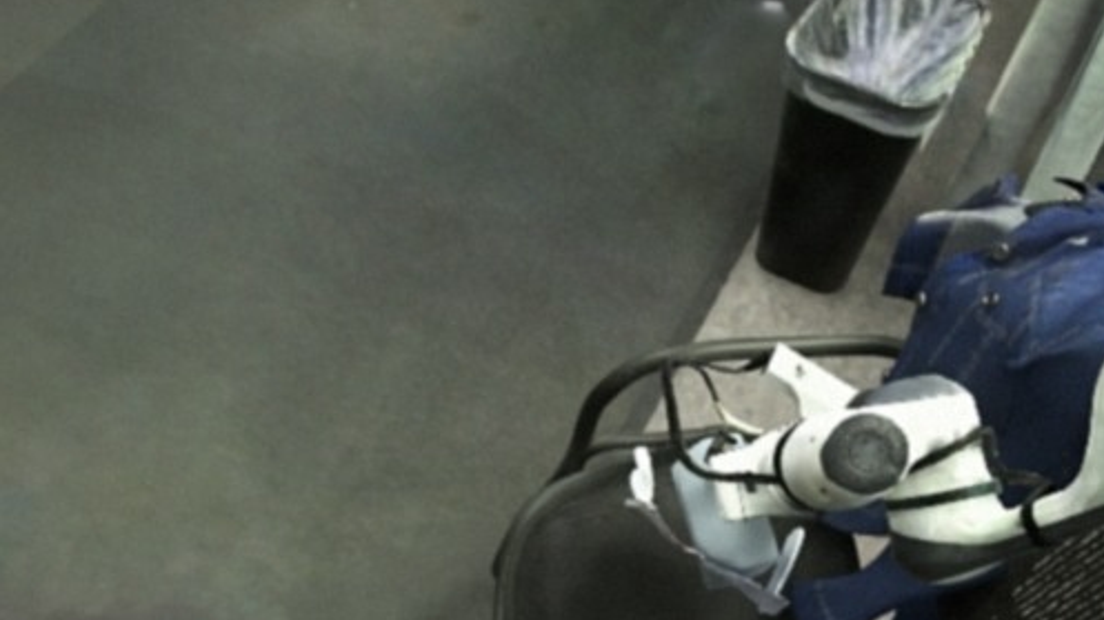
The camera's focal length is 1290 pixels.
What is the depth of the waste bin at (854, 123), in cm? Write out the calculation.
Real size ≈ 26.0 cm
Edges: (782, 82), (915, 152)
Apparent size = sqrt((915 - 782)^2 + (152 - 82)^2) = 150 px
Depth = focal length * real size / apparent size = 1290 * 26.0 / 150 = 223.6 cm
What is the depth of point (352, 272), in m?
2.44
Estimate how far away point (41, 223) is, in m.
2.43
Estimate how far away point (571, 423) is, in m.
2.29
